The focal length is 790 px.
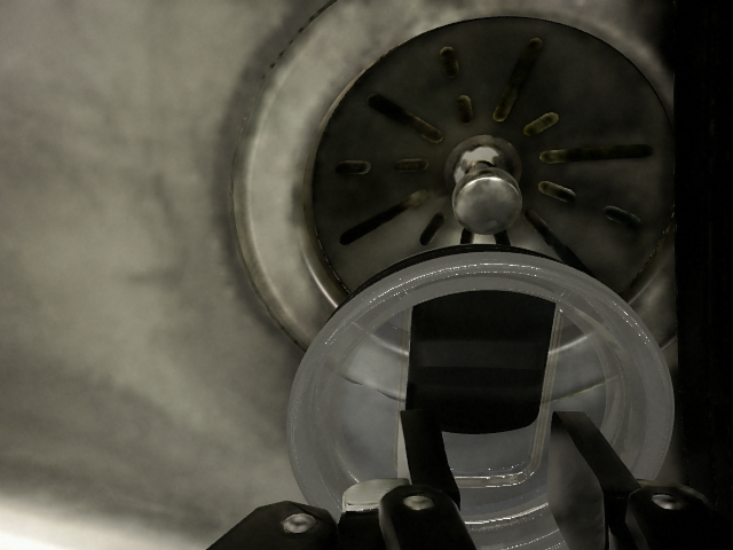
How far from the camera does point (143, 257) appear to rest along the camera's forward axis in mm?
182

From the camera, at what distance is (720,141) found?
0.159m

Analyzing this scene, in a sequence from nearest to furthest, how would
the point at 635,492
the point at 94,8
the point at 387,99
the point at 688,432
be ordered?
the point at 635,492 → the point at 94,8 → the point at 387,99 → the point at 688,432

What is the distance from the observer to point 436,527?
11.4 centimetres

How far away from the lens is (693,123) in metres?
0.159

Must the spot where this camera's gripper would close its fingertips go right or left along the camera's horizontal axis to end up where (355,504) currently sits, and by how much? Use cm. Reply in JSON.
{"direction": "left", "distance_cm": 2.8}

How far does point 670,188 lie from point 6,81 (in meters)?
0.145

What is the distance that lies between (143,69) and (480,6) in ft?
0.224

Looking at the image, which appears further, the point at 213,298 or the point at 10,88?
the point at 213,298

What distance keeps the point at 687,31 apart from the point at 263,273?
0.104 m

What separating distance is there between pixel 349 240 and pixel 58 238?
0.067 m

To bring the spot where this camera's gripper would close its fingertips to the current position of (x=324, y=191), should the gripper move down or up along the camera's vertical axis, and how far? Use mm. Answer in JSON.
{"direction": "up", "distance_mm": 57}

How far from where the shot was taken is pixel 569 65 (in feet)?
0.560

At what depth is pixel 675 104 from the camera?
15.5cm

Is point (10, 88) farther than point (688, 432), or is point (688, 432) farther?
point (688, 432)

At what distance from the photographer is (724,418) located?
19.7 centimetres

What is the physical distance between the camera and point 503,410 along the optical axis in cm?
19.2

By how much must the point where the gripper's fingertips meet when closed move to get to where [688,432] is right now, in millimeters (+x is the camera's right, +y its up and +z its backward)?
(56, -2, -34)

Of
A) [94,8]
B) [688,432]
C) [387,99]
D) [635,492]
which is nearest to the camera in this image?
[635,492]

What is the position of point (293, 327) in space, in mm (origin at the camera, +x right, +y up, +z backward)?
(-18, -13, -198)

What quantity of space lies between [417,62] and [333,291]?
60mm

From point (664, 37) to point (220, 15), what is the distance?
8.8 centimetres

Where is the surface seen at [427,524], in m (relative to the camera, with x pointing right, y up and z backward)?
(0.009, -0.036, -0.115)

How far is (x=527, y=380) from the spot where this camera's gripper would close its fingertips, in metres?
0.025

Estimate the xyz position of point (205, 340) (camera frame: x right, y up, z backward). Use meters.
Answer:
(-0.040, -0.016, -0.195)

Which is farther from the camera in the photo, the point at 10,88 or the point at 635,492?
the point at 10,88

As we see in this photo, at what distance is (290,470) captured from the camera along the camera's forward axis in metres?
0.213
